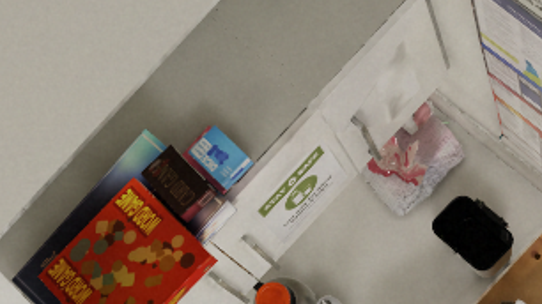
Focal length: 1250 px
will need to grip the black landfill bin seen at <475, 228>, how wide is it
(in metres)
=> 0.15 metres
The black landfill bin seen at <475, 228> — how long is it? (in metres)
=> 0.22 metres
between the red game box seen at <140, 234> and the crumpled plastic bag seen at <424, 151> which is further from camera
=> The crumpled plastic bag
